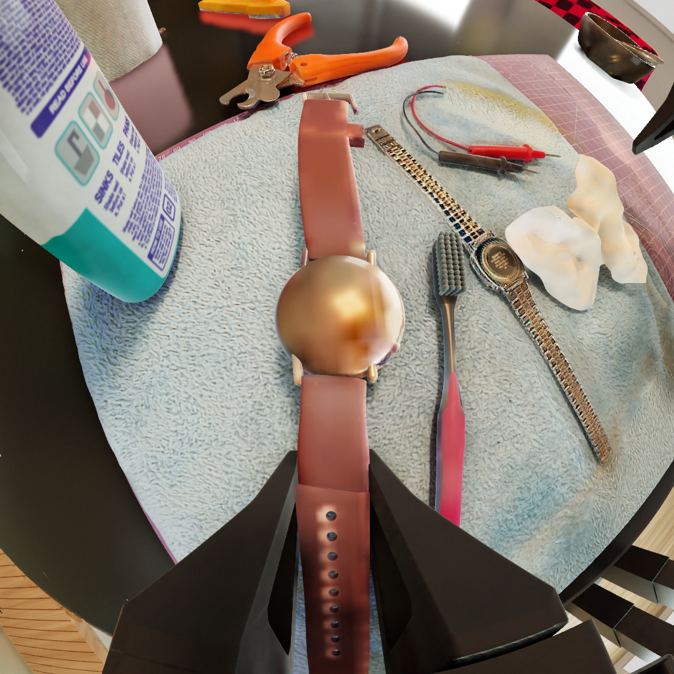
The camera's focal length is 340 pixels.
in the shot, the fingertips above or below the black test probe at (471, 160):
Below.
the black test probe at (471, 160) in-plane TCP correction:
7.6 cm to the right, 10.5 cm up.
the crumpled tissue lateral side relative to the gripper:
Right.
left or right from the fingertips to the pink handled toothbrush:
Right.
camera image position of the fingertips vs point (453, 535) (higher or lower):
Higher.
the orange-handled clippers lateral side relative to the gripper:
Left.
